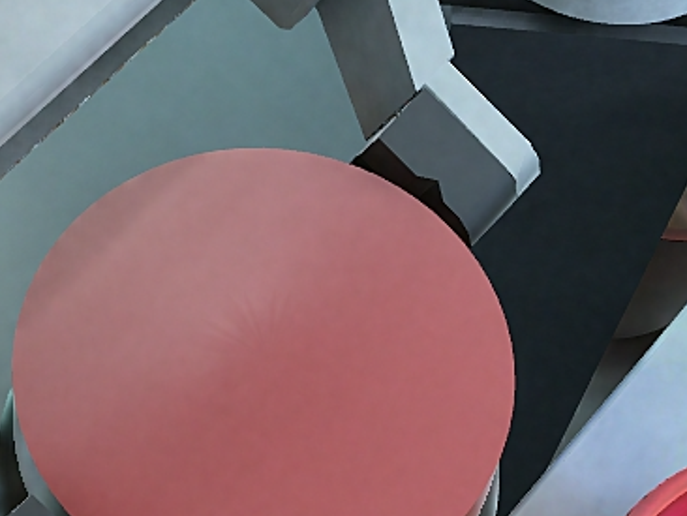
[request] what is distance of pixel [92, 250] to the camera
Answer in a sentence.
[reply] The distance from the camera to pixel [92, 250] is 239 millimetres.
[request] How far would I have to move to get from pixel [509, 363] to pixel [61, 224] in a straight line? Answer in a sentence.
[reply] The direct distance between pixel [509, 363] and pixel [61, 224] works out to 1526 millimetres.
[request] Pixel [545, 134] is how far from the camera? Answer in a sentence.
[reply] In this image, the depth of pixel [545, 134] is roughly 1004 millimetres.
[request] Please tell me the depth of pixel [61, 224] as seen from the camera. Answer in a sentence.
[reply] Along the camera's viewing axis, pixel [61, 224] is 1742 millimetres out.
